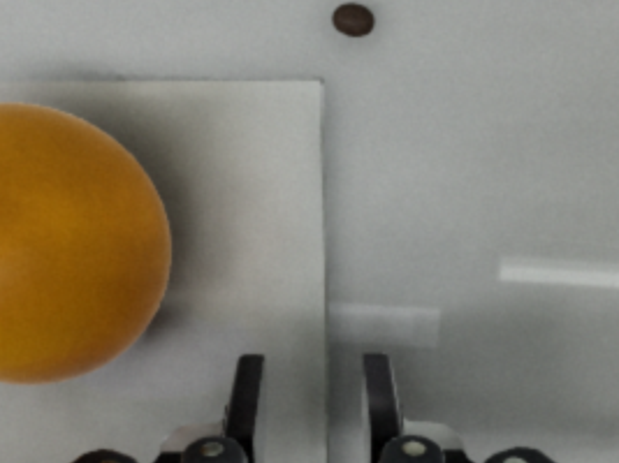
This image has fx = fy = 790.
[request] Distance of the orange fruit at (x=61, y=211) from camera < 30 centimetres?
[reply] Yep
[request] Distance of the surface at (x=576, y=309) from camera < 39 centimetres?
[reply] Yep
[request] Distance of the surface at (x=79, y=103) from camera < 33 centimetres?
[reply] Yep
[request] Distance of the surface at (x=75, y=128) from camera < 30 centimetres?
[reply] Yep
